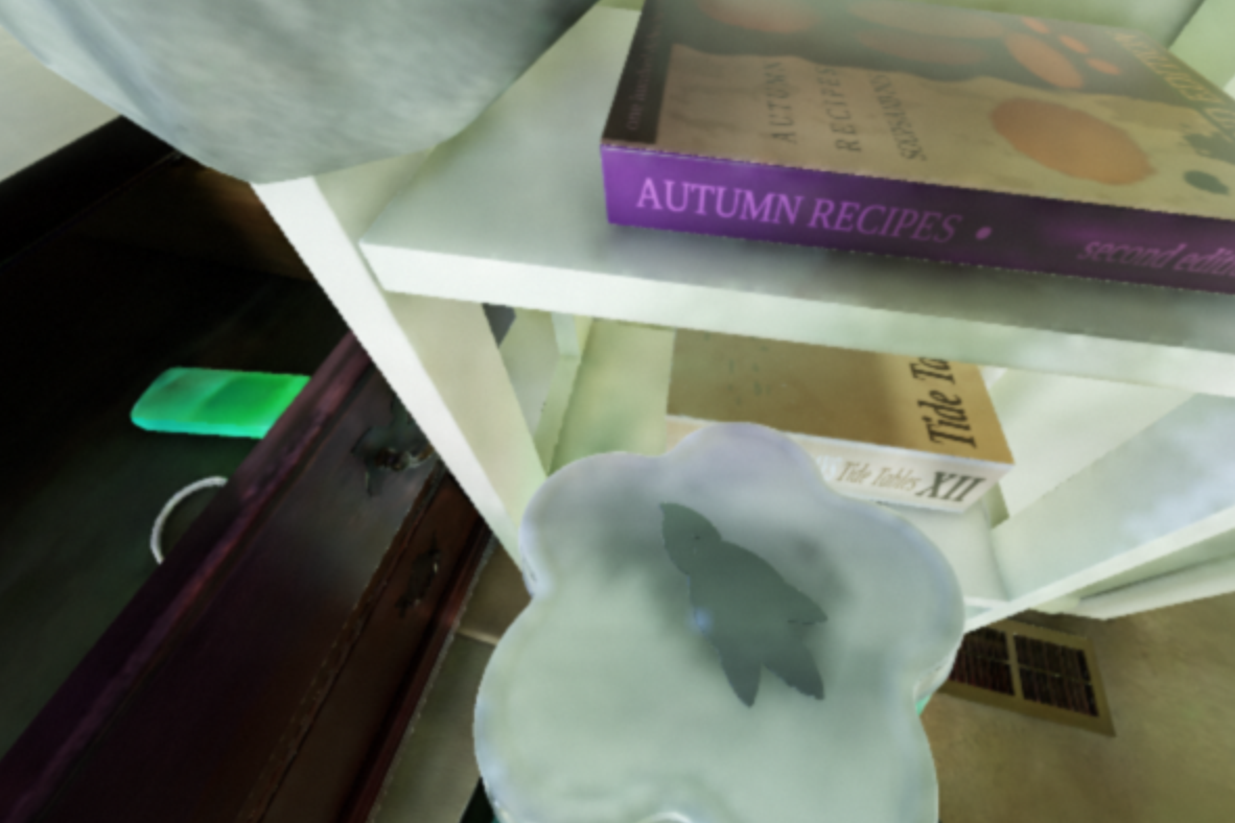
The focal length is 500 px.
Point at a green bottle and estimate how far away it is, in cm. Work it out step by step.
Position in the image: (226, 412)
Endpoints: (217, 434), (222, 369)
Size in pixels = √((222 − 217)² + (434 − 369)²) = 65 px
Actual size ≈ 3.7 cm
Distance from the camera = focal length × actual size ÷ size in pixels = 500 × 3.7 ÷ 65 = 28.5 cm
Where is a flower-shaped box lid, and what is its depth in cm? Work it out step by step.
Position in the image: (793, 688)
Endpoints: (514, 622), (921, 724)
Size in pixels = √((921 − 514)² + (724 − 622)²) = 420 px
Actual size ≈ 8.4 cm
Distance from the camera = focal length × actual size ÷ size in pixels = 500 × 8.4 ÷ 420 = 10.0 cm
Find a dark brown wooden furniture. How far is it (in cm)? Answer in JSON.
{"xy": [373, 675], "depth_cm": 58.3}
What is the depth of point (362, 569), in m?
0.238
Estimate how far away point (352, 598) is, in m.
0.235
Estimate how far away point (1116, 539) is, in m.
0.233
